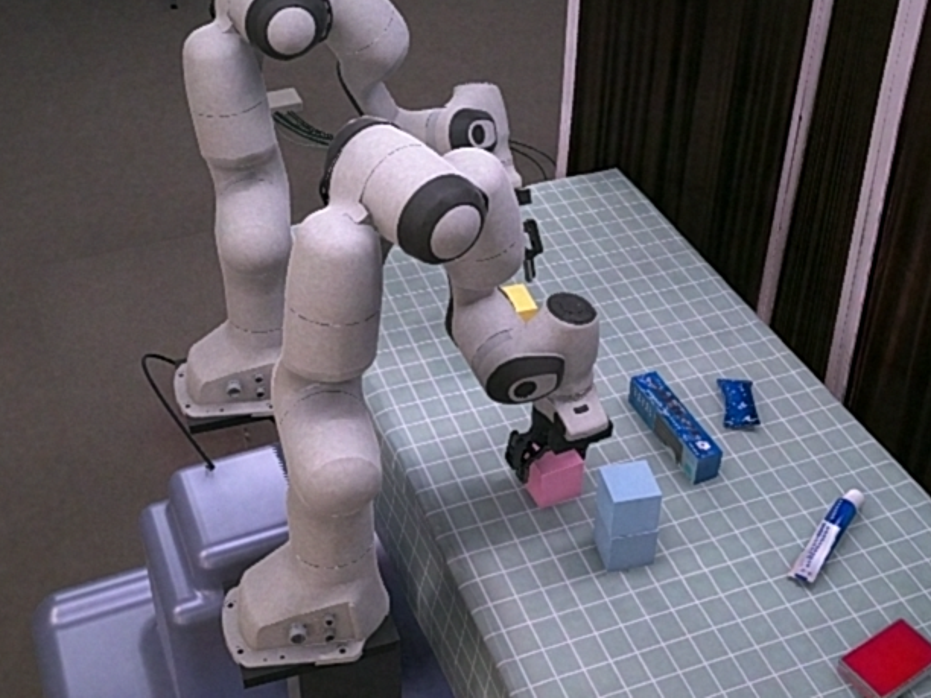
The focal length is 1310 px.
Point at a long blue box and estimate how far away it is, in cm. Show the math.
Position in the image: (676, 429)
Endpoints: (634, 376), (715, 477)
Size in the image = √((715 - 634)² + (477 - 376)²) = 129 px
Actual size ≈ 21.6 cm
Depth = focal length × actual size / size in the image = 1310 × 21.6 / 129 = 219.3 cm
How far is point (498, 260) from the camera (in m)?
1.565
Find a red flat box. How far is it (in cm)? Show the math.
Position in the image: (883, 659)
Endpoints: (874, 634), (909, 684)
Size in the image = √((909 - 874)² + (684 - 634)²) = 61 px
Actual size ≈ 8.1 cm
Depth = focal length × actual size / size in the image = 1310 × 8.1 / 61 = 174.0 cm
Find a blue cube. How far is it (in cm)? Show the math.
Position in the image: (616, 485)
Endpoints: (622, 464), (634, 533)
Size in the image = √((634 - 622)² + (533 - 464)²) = 70 px
Actual size ≈ 9.7 cm
Depth = focal length × actual size / size in the image = 1310 × 9.7 / 70 = 181.5 cm
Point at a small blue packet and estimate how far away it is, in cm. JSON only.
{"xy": [746, 408], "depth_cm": 212.6}
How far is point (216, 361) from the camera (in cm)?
207.8
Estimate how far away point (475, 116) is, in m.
2.056
